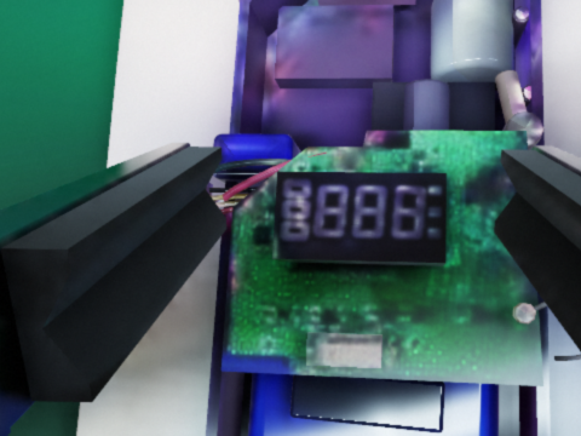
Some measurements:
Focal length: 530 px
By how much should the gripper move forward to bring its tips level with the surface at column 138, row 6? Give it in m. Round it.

Approx. 0.10 metres.

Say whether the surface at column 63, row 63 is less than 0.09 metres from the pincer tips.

No.

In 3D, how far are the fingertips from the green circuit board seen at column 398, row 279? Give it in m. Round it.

Approx. 0.03 metres.

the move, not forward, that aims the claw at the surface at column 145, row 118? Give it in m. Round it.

Left 0.08 metres, then up 0.01 metres.

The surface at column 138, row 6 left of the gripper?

Yes.

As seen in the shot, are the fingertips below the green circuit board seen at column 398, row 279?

No.

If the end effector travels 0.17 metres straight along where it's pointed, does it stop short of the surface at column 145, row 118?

No.

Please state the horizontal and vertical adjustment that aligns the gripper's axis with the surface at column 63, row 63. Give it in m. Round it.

Left 0.12 metres, then up 0.03 metres.

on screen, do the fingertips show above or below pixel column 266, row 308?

Above.

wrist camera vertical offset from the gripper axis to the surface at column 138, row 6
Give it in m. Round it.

Up 0.05 metres.

